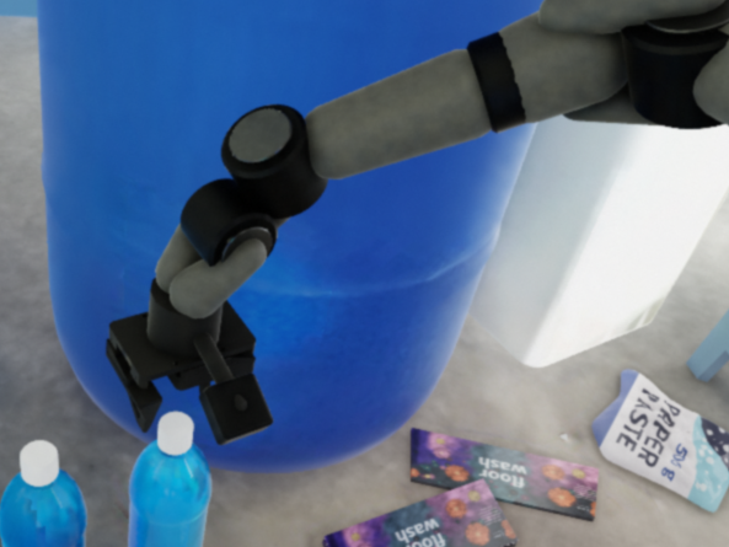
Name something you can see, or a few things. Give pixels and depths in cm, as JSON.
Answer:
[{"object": "floral rectangle", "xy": [455, 540], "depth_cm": 107.7}, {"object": "unlabelled blue bottle", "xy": [167, 497], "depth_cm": 81.6}]

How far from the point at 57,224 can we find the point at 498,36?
54.2 cm

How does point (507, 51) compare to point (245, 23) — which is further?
point (245, 23)

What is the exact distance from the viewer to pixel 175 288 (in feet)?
2.232

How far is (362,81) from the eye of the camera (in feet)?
2.427

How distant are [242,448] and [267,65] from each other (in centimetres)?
46.1

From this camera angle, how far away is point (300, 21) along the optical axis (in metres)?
0.699

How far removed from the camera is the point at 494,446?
1.210 m

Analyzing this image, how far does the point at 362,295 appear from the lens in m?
0.897

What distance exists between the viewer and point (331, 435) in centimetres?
103.3

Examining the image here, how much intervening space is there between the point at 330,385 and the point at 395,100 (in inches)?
16.19

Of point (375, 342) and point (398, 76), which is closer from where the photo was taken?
point (398, 76)

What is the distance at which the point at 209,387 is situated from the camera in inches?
26.43

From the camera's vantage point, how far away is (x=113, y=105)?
2.614ft

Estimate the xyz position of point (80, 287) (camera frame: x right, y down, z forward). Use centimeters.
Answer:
(-30.0, 1.4, 97.1)

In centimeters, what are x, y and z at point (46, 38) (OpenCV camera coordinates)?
(-29.3, -21.7, 85.2)

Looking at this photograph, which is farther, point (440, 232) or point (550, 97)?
point (440, 232)

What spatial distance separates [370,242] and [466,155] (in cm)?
11.3
